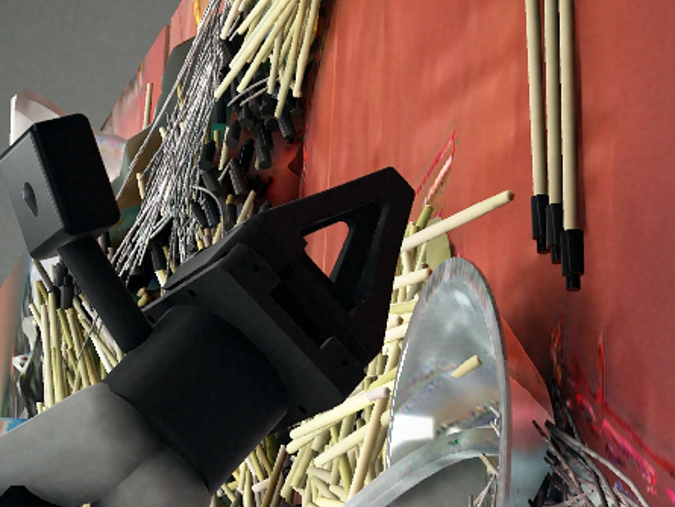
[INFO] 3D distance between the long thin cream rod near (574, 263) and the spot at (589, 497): 9 cm.
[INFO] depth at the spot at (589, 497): 80 cm.
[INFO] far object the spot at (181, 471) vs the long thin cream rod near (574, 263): The long thin cream rod near (574, 263).
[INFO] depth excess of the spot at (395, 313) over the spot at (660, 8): 23 cm.
